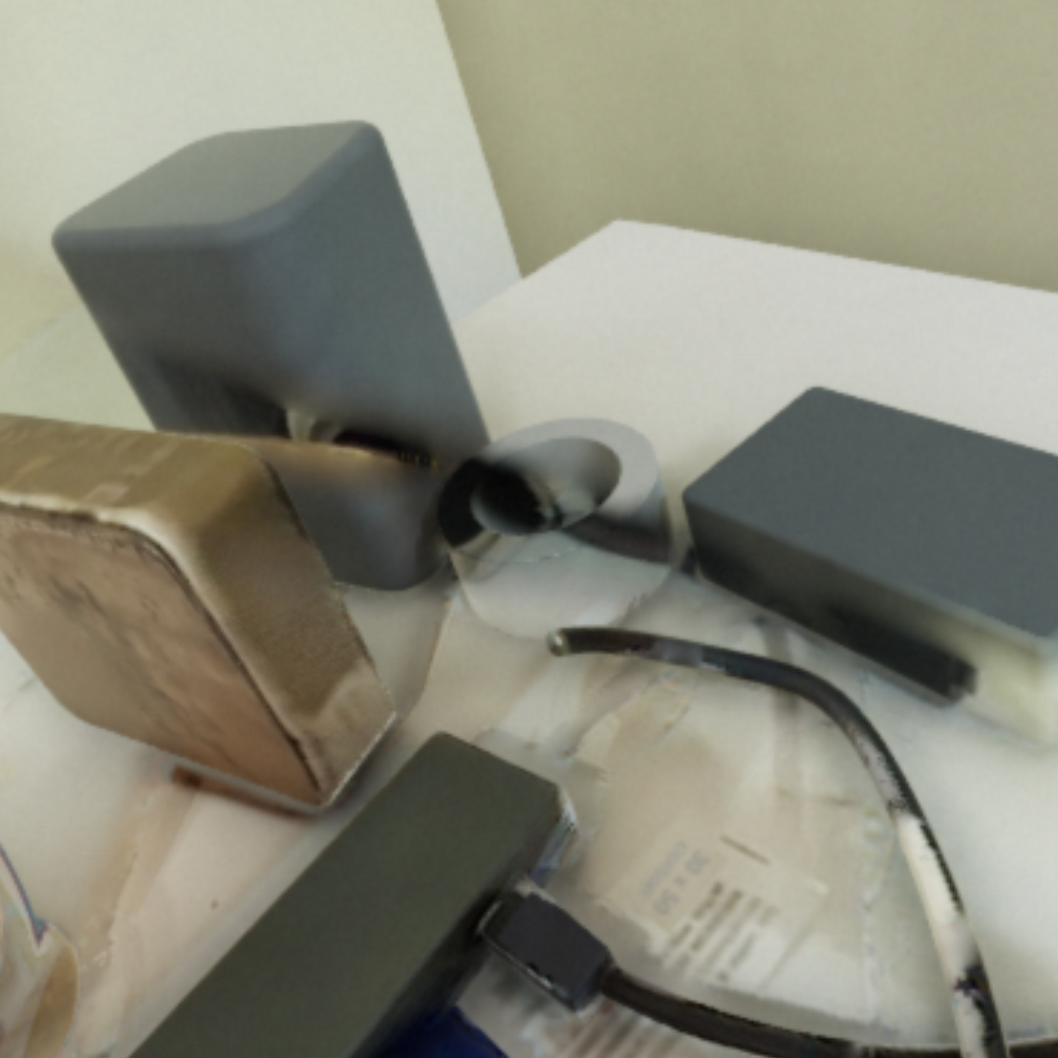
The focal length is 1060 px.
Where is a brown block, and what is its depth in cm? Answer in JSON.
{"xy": [225, 566], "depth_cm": 16.9}
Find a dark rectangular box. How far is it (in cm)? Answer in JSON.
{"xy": [967, 594], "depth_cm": 17.2}
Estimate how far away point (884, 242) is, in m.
0.323
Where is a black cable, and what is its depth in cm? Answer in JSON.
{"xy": [976, 1030], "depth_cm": 12.0}
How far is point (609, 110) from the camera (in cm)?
37.1
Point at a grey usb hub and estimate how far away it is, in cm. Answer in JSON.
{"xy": [296, 1030], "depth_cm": 15.0}
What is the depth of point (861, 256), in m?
0.332
